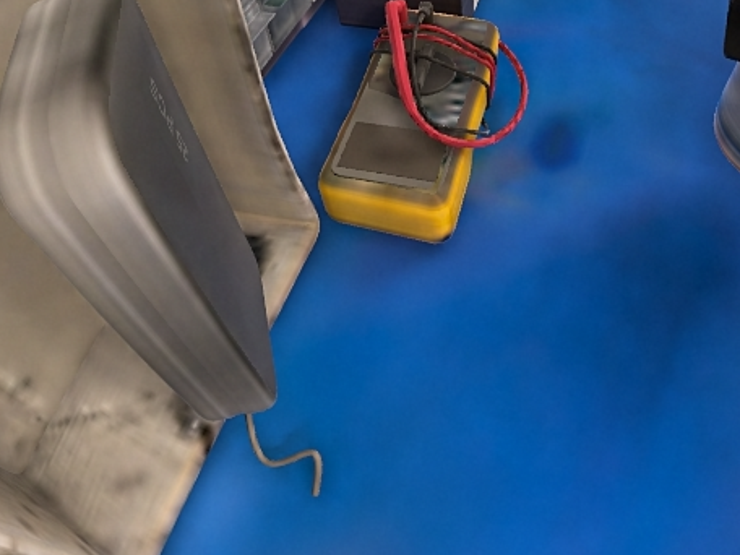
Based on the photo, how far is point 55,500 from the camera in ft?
1.041

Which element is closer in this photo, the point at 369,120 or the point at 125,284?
the point at 125,284

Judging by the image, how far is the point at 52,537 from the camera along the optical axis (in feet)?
0.842

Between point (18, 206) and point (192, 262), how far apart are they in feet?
0.234

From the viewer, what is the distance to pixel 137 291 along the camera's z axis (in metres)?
0.215

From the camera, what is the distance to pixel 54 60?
177 mm

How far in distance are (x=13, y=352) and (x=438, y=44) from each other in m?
0.325

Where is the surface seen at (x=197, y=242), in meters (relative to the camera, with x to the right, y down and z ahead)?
(-0.065, -0.013, 0.242)

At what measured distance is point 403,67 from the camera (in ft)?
1.265

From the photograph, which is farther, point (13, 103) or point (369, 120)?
point (369, 120)

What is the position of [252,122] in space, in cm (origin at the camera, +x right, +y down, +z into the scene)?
(-6.0, -7.8, 32.5)

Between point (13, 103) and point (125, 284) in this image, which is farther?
point (125, 284)

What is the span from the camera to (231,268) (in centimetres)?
29.3

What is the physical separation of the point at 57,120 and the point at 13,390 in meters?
0.197

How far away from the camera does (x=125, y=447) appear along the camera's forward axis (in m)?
0.335

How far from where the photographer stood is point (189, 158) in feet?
0.843

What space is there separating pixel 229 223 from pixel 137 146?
12.4cm
